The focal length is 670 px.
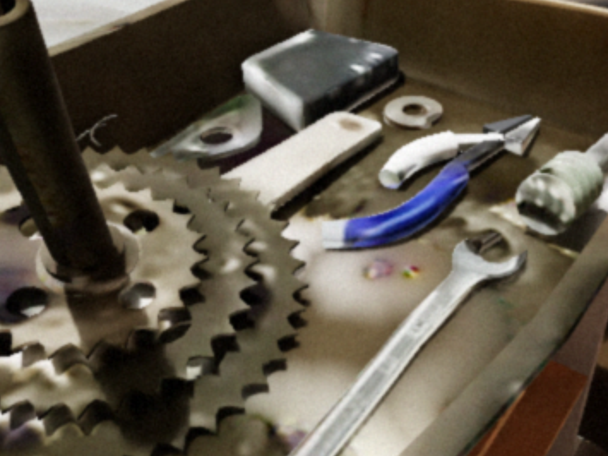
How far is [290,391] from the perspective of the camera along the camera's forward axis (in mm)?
260

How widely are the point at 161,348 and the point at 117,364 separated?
0.02 metres

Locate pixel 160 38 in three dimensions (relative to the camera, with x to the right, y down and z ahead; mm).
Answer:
(-79, -109, 400)

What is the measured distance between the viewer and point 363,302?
0.29m

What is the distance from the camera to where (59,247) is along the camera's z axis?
25.9cm

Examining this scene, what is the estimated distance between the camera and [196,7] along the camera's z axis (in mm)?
416

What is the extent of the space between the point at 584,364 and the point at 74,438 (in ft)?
2.27

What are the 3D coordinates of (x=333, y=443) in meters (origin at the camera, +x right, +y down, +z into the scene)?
(0.012, 0.075, 0.235)

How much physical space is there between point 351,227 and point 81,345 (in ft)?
0.42

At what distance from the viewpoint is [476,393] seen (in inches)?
6.59

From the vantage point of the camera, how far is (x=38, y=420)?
251 millimetres

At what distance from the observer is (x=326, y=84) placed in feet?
1.33

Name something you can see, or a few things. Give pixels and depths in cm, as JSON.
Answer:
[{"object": "silver wrench", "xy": [403, 347], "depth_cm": 26.4}, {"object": "dark grey metal block", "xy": [304, 72], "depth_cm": 42.1}, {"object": "ribbed metal cylinder", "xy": [548, 194], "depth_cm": 29.8}, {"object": "chainring crankset", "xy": [101, 386], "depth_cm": 25.1}, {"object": "metal hanger plate", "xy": [245, 134], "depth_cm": 40.7}]

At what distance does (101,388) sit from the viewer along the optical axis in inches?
9.85
